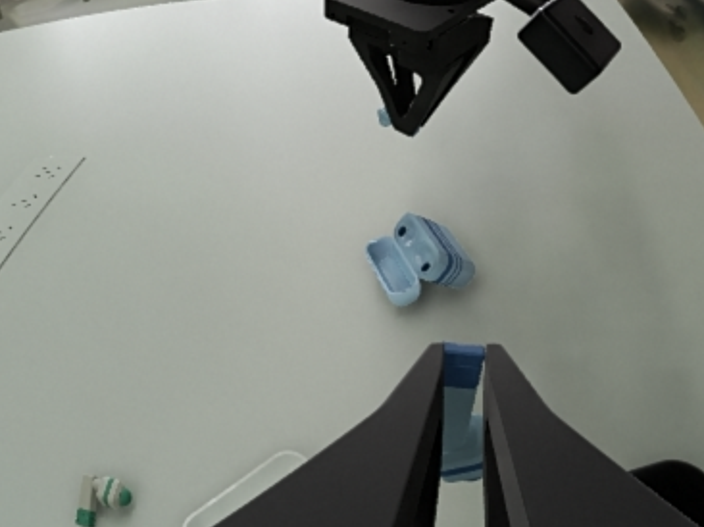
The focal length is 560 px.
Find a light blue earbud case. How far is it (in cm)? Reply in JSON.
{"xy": [399, 272], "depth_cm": 32.8}
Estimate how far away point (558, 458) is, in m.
0.060
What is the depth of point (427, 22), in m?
0.258
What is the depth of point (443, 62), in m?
0.281
